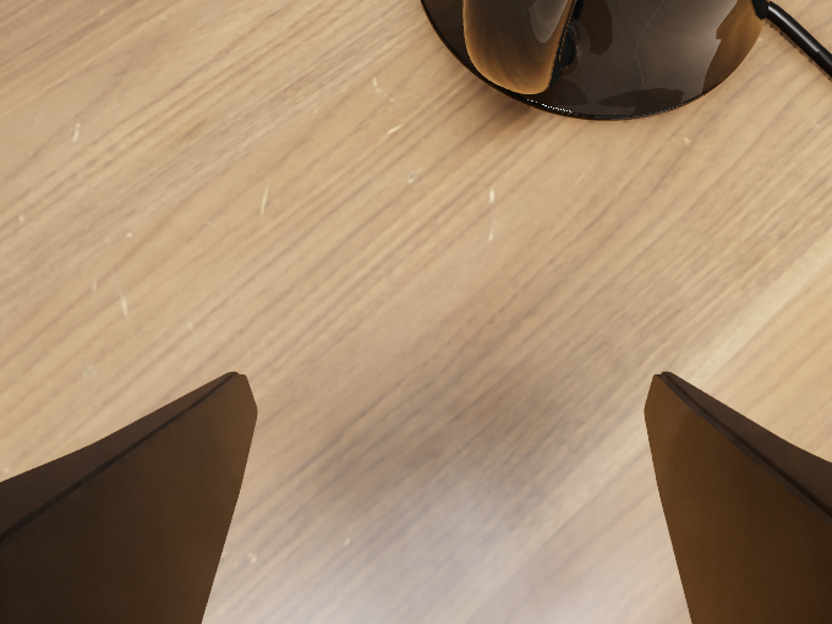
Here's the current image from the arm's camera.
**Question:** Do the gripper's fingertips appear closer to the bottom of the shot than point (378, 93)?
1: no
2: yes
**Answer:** 2: yes

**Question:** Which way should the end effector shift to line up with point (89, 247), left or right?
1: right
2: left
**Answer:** 2: left

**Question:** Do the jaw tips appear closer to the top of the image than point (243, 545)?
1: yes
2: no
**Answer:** 1: yes

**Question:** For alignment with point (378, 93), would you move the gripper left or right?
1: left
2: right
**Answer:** 1: left

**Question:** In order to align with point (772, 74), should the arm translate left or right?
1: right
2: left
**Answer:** 1: right

